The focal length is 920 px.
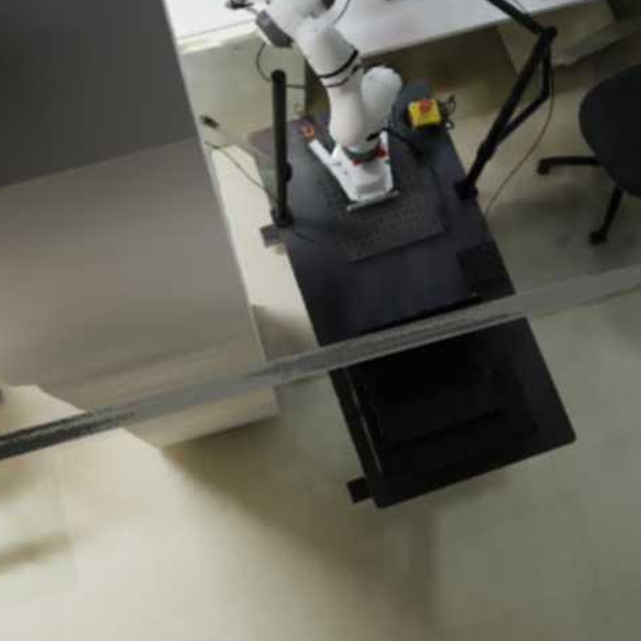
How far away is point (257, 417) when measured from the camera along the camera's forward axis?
11.259 feet

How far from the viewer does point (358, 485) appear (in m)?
3.393

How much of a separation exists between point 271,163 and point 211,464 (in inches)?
57.83

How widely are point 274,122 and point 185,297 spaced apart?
2.145 feet

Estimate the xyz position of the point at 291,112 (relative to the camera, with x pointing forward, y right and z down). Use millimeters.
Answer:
(3648, -115, -837)

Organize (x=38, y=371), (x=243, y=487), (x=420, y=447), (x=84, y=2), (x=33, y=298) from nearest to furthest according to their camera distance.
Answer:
(x=84, y=2) → (x=33, y=298) → (x=38, y=371) → (x=420, y=447) → (x=243, y=487)

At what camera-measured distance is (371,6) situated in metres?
3.151

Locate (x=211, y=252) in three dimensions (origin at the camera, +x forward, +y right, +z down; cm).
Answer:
(138.1, -16.6, -10.3)

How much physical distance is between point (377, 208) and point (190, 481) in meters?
1.344

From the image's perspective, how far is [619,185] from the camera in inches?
130.40

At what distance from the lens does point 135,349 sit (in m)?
1.849

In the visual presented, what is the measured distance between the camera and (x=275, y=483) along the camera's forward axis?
3.482 metres

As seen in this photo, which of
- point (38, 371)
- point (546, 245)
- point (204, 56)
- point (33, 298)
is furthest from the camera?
point (546, 245)

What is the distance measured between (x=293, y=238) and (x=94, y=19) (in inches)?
69.98

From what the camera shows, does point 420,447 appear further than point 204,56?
No

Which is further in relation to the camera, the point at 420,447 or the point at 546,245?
the point at 546,245

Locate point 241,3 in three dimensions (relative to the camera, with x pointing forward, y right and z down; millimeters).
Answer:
(2521, -223, -893)

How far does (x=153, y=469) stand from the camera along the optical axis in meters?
3.482

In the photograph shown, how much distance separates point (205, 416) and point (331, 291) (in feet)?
2.097

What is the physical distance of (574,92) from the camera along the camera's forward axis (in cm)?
385.9

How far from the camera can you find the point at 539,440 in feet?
8.763

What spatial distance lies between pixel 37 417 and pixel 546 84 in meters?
2.227
